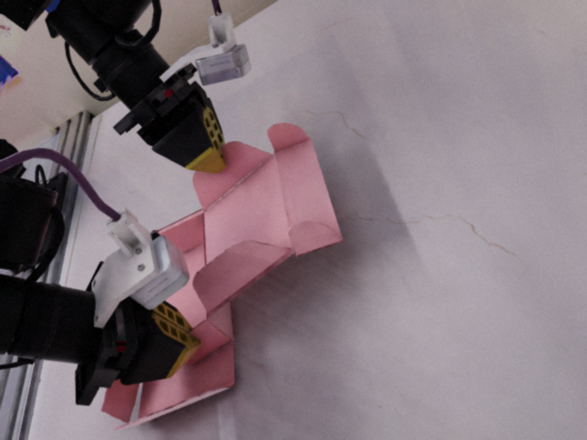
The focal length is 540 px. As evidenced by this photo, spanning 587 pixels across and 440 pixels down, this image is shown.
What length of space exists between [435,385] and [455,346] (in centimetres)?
3.2

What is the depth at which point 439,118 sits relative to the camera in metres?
0.552

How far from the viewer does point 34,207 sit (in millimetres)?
385

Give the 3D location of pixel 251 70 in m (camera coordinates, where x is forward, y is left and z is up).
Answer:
(0.837, 0.066, 0.232)

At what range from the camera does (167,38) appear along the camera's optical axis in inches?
40.13

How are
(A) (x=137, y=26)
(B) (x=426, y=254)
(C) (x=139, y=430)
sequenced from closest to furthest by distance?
1. (B) (x=426, y=254)
2. (C) (x=139, y=430)
3. (A) (x=137, y=26)

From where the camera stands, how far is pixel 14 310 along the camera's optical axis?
0.381m

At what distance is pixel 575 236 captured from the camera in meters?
0.397

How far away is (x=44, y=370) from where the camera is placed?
614 mm

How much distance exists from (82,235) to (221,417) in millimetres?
425

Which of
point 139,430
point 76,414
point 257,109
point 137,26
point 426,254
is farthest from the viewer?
point 137,26

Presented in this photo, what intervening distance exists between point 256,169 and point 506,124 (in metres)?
0.243

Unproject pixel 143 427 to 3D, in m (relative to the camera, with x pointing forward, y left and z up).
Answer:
(0.487, 0.136, -0.188)

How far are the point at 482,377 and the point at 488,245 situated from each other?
0.110 metres

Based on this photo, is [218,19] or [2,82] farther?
[2,82]

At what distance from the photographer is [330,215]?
455mm

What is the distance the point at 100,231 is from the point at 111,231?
0.372m

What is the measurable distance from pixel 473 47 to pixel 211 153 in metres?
0.317

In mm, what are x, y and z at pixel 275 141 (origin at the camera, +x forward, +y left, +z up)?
(534, 18, 78)

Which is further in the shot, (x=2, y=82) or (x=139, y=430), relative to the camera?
(x=2, y=82)

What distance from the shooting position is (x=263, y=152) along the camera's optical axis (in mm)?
538

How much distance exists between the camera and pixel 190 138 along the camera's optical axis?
511 mm
